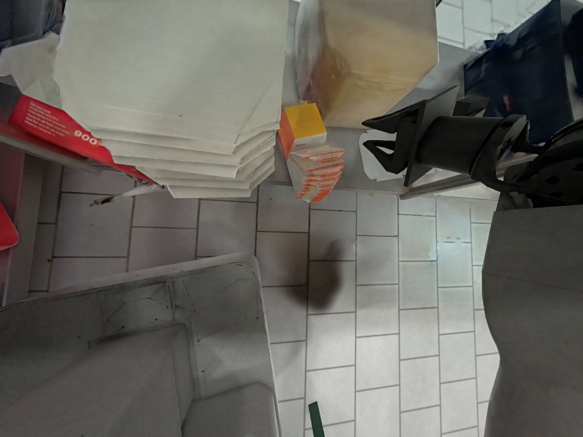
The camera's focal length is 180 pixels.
Question: Identify the one closer to the camera: the dark blue package at (503, 70) or point (117, 296).
Answer: Point (117, 296)

Question: Depth-wise, point (319, 72) or point (421, 147): which comes first?
Answer: Point (421, 147)

Question: Find the depth of point (9, 236).
Answer: 373 millimeters

Question: Which sits closer to the camera, point (387, 151) or point (396, 122), in this frame?
Answer: Point (396, 122)

Question: Is point (88, 384) more than 600 millimeters from where the picture was taken? (yes/no)
Answer: No

Question: I need the actual distance from point (319, 72) to point (9, 236), not the on-screen one.
Answer: 777 millimeters

